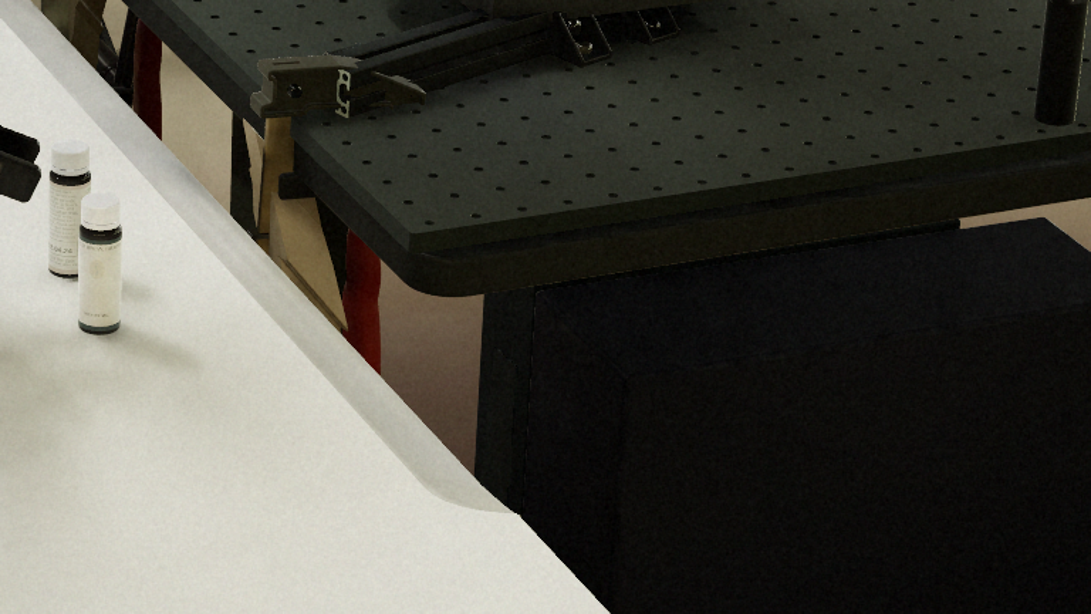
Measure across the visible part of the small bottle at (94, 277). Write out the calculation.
Actual size ~ 2.4 cm
Opposite edges: (78, 277), (121, 277)
Apparent size = 121 - 78 = 43 px
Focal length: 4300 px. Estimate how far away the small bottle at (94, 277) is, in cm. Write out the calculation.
Depth = focal length * actual size / apparent size = 4300 * 2.4 / 43 = 240.0 cm
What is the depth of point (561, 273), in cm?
253.1
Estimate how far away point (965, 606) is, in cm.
319.9
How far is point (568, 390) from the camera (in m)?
3.07
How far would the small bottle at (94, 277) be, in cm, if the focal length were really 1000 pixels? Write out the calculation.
Depth = focal length * actual size / apparent size = 1000 * 2.4 / 43 = 55.8 cm
